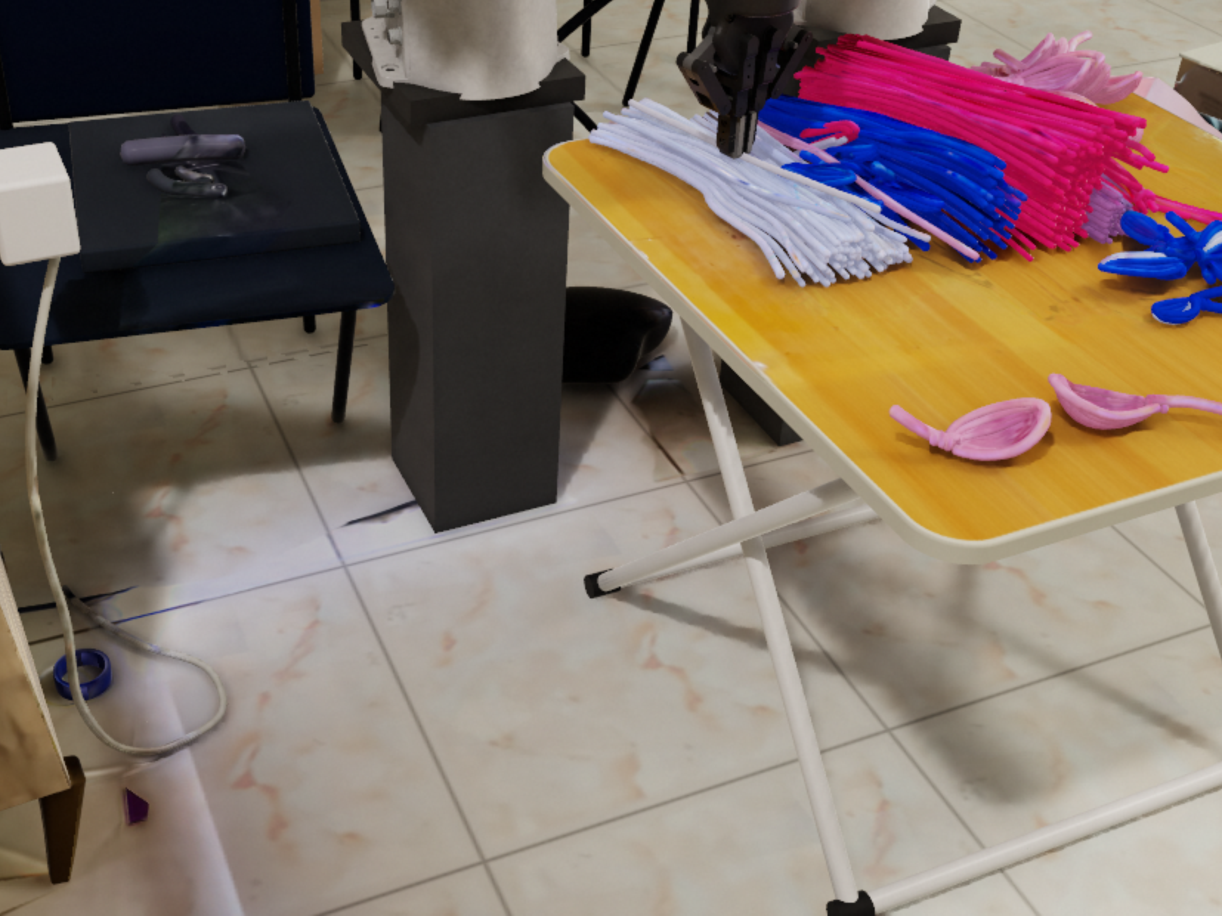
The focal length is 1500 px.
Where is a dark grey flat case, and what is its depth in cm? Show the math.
Position in the image: (183, 188)
Edges: (75, 197), (339, 171)
Size in the image = √((339 − 75)² + (197 − 171)²) = 265 px
True size ≈ 26.1 cm
Depth = focal length × true size ÷ size in the image = 1500 × 26.1 ÷ 265 = 147.7 cm
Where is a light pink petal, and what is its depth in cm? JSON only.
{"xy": [1106, 404], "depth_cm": 97.2}
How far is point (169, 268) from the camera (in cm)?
141.4
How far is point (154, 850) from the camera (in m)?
1.24
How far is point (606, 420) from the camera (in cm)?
176.5
